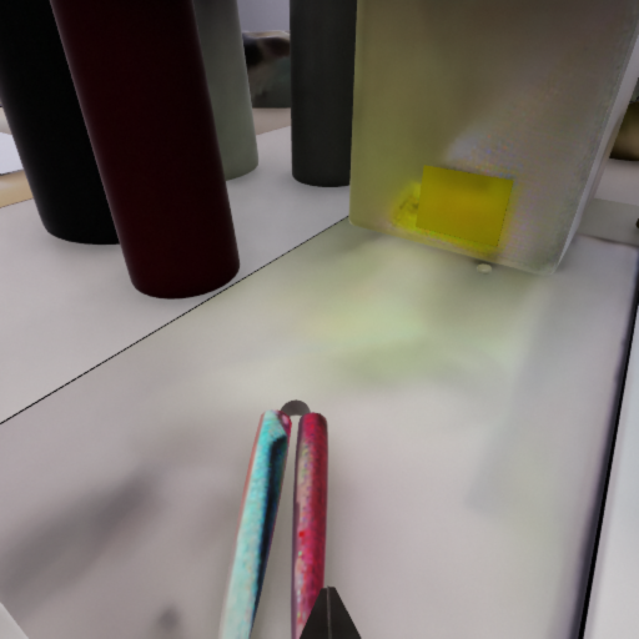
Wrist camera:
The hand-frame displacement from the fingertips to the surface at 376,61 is 1.0 inches to the right, 6.6 inches up and 5.5 inches forward.
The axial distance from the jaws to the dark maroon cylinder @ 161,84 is 3.2 inches.
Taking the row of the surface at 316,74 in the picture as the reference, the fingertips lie below it.
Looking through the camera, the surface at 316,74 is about 11.4 inches away.
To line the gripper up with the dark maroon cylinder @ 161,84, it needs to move 2.3 inches to the left.
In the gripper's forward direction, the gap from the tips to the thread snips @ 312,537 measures 0.7 inches.
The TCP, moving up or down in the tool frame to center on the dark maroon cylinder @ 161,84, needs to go 5.1 inches up.
